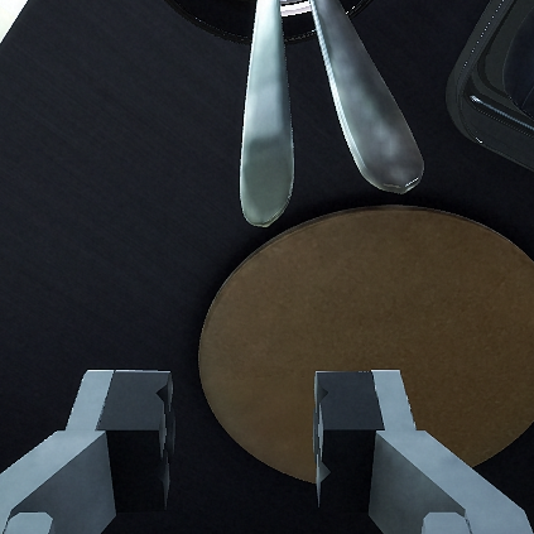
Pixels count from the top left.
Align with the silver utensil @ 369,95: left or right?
Right
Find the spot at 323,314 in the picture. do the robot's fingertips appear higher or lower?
Lower
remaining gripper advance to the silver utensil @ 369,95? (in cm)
5 centimetres
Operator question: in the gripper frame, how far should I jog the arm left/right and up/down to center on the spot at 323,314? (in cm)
Right by 3 centimetres, down by 11 centimetres
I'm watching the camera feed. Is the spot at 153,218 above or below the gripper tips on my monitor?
Above
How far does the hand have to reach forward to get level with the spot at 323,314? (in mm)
194 millimetres
